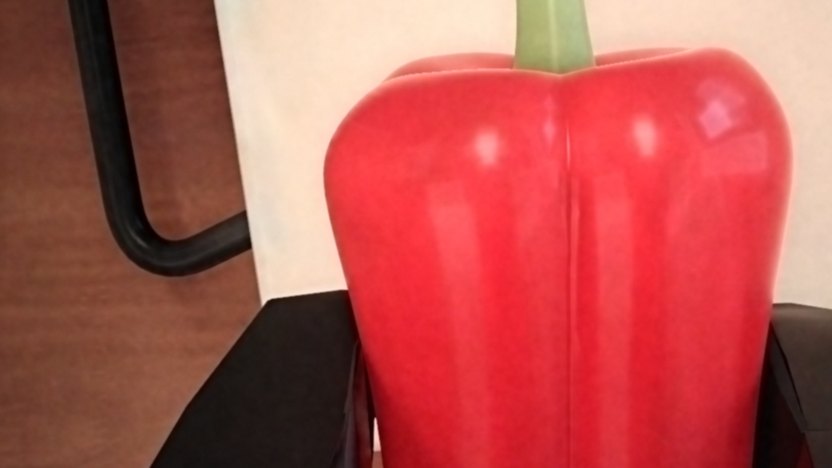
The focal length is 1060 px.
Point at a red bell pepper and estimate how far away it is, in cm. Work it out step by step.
Pixel: (576, 299)
Edge pixels: (335, 242), (783, 242)
Span in the image = 783 - 335 = 448 px
Actual span ~ 4.0 cm
Depth = focal length * actual span / span in the image = 1060 * 4.0 / 448 = 9.5 cm
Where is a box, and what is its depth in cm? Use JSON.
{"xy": [120, 170], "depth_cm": 23.0}
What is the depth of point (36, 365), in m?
0.281
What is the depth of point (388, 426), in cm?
10.0
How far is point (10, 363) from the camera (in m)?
0.282
